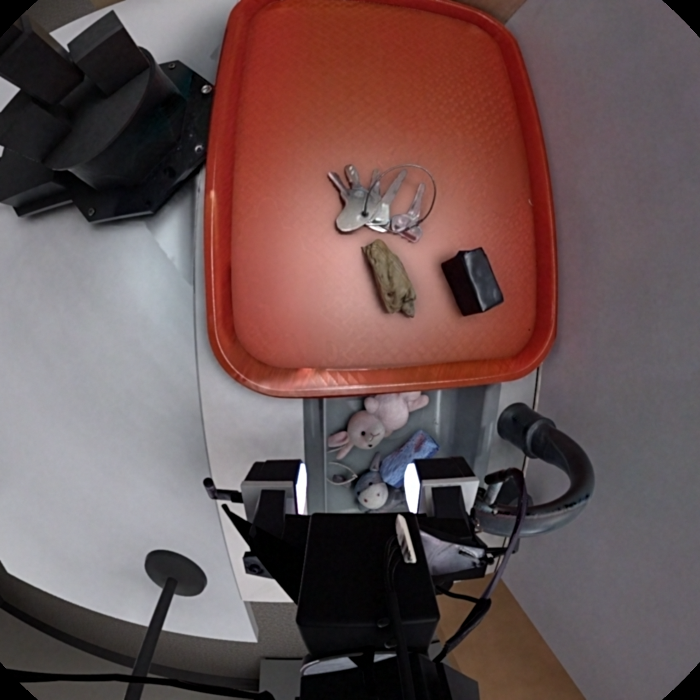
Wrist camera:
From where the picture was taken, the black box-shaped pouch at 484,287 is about 0.22m away.
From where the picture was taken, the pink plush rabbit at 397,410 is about 0.31m away.
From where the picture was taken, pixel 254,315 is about 0.24m away.
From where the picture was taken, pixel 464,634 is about 0.07m away.
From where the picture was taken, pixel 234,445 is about 0.26m away.
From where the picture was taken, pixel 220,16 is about 0.18m away.
